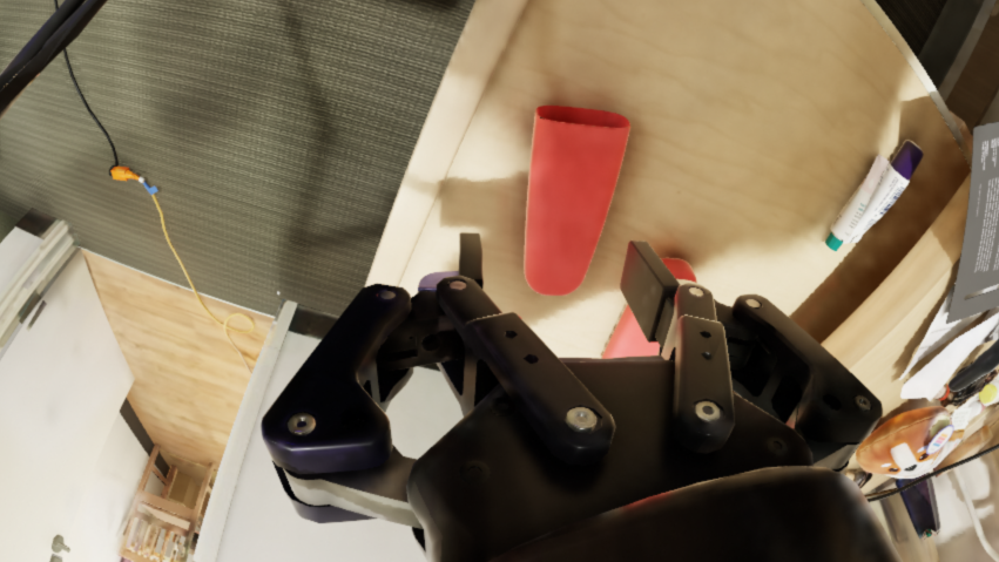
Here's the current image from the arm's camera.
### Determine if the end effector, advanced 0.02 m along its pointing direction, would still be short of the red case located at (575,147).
Yes

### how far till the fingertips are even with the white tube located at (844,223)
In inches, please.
Still 2 in.

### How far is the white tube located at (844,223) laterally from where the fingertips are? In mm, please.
Should be 201 mm right.

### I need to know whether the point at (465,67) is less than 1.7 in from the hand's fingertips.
No

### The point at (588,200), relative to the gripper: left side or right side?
Right, I think.

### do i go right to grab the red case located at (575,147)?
Yes

